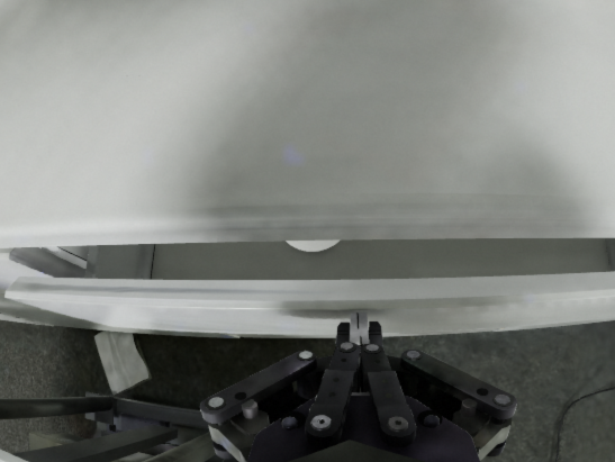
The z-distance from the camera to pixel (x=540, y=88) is 162 millimeters.
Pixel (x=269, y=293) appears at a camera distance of 211 millimeters.
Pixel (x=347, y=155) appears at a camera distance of 157 millimeters.
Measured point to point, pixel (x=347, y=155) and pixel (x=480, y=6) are 137 millimeters apart.
